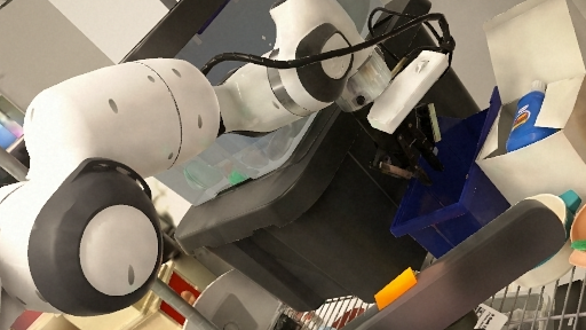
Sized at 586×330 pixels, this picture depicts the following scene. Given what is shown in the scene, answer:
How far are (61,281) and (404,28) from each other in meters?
0.50

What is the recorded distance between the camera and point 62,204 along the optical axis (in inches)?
18.45

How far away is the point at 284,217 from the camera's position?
0.93 m

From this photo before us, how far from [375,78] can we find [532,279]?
337 mm

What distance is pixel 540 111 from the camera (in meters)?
0.83

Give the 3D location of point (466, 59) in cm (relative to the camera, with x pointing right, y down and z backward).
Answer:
(50.8, -31.0, -184.2)

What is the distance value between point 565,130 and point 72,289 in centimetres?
63.1

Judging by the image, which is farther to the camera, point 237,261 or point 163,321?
point 163,321

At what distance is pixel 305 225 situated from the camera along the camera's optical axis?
97.7cm

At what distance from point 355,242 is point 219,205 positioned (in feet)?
0.88

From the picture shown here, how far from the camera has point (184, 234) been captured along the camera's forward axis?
1.16 meters

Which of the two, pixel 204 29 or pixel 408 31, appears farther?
pixel 408 31

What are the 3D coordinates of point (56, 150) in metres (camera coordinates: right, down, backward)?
(-0.193, -0.011, -0.531)

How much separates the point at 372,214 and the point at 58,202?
61.6 cm

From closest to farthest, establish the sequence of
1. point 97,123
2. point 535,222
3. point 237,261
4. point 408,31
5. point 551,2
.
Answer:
point 535,222 < point 97,123 < point 551,2 < point 408,31 < point 237,261

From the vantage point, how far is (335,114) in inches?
39.31

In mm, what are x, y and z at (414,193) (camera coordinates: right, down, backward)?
(193, 44, -995)

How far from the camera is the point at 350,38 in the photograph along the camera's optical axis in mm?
843

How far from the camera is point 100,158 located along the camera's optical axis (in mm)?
509

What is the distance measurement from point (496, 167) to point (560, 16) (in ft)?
0.76

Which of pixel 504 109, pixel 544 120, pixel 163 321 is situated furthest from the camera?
pixel 163 321

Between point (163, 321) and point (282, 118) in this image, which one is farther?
point (163, 321)

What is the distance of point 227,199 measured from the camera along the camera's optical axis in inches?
43.85
